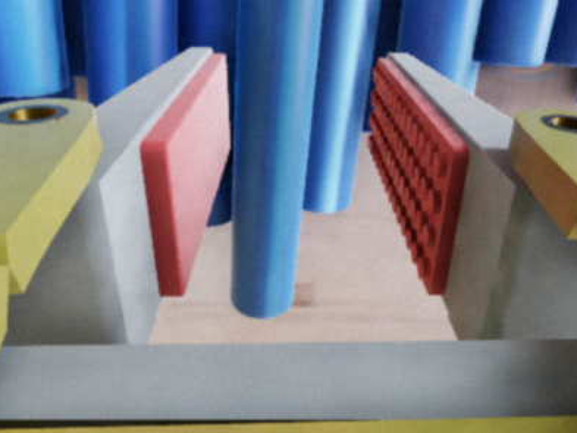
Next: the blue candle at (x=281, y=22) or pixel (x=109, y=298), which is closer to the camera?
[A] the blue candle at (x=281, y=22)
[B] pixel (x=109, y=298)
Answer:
B
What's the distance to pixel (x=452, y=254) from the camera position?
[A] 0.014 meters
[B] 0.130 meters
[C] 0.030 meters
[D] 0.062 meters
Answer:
D
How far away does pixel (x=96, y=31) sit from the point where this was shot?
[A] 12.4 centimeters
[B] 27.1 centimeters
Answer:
A
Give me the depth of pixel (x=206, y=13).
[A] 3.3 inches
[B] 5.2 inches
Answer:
B
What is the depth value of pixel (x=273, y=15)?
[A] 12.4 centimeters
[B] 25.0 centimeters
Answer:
A
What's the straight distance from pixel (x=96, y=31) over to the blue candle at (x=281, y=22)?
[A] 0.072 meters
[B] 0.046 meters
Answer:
B
